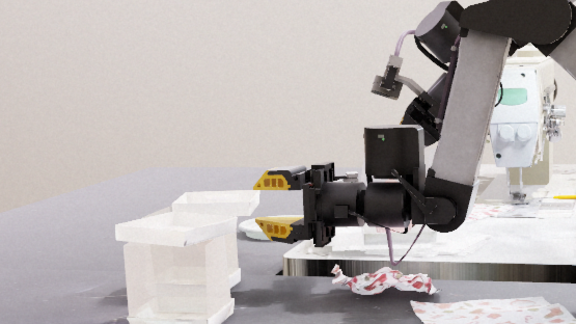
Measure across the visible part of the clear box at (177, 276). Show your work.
Actual size ~ 8.4 cm
Opposite edges: (175, 246), (180, 318)
Size in the image = sqrt((180 - 175)**2 + (318 - 246)**2) = 72 px
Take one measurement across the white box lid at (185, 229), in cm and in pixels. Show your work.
Actual size ~ 13.6 cm
Opposite edges: (115, 229), (235, 229)
Size in the image = 235 - 115 = 120 px
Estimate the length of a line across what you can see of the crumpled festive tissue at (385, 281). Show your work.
Actual size ~ 12.6 cm
Opposite edges: (333, 279), (431, 283)
Size in the image = sqrt((431 - 333)**2 + (283 - 279)**2) = 98 px
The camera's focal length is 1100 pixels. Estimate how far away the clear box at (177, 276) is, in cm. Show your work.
Distance from the camera = focal length * actual size / size in the image = 1100 * 8.4 / 72 = 128.3 cm
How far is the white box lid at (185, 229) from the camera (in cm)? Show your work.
Distance from the camera = focal length * actual size / size in the image = 1100 * 13.6 / 120 = 124.7 cm
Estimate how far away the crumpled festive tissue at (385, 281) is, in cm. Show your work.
Distance from the camera = focal length * actual size / size in the image = 1100 * 12.6 / 98 = 141.4 cm
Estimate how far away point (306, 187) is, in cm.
137.1
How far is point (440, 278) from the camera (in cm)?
147.4
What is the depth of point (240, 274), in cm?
148.7
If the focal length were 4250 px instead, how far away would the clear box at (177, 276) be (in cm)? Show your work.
Distance from the camera = focal length * actual size / size in the image = 4250 * 8.4 / 72 = 495.8 cm
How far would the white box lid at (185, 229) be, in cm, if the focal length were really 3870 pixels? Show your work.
Distance from the camera = focal length * actual size / size in the image = 3870 * 13.6 / 120 = 438.6 cm
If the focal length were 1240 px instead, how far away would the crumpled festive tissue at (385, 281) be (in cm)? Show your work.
Distance from the camera = focal length * actual size / size in the image = 1240 * 12.6 / 98 = 159.4 cm
